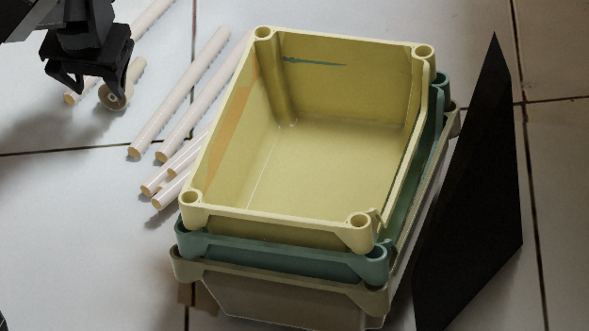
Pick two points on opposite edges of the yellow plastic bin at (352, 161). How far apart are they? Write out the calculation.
Actual span ≈ 23.3 cm
Edge pixels: (211, 123), (414, 152)
Span in pixels = √((414 − 211)² + (152 − 123)²) = 205 px
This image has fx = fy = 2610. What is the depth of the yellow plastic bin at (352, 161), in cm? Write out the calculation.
Distance = focal length × actual span ÷ span in pixels = 2610 × 23.3 ÷ 205 = 296.6 cm
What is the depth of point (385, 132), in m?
3.091
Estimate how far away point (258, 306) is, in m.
2.968
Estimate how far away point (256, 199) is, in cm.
303.9
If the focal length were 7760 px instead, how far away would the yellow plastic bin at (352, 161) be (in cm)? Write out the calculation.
Distance = focal length × actual span ÷ span in pixels = 7760 × 23.3 ÷ 205 = 882.0 cm
